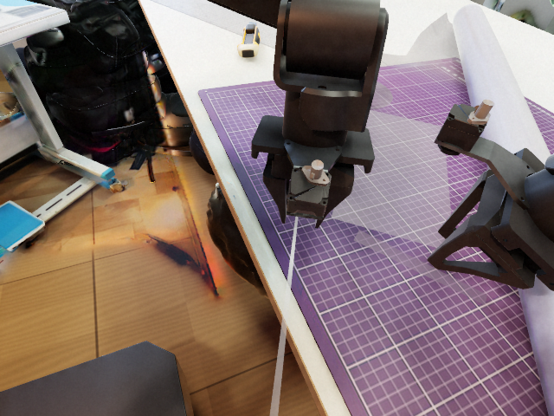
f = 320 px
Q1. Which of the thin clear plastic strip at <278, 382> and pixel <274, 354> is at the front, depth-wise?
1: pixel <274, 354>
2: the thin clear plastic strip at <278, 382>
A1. 2

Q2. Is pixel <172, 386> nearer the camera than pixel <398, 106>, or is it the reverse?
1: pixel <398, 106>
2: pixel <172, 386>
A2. 1

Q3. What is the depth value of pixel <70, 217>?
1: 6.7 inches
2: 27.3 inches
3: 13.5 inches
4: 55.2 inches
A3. 4

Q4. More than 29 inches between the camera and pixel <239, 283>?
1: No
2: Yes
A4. 2

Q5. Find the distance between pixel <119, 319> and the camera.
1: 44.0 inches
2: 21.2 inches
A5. 1

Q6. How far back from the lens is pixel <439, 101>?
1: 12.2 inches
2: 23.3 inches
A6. 2

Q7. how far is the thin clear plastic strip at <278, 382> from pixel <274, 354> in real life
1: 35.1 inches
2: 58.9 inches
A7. 1

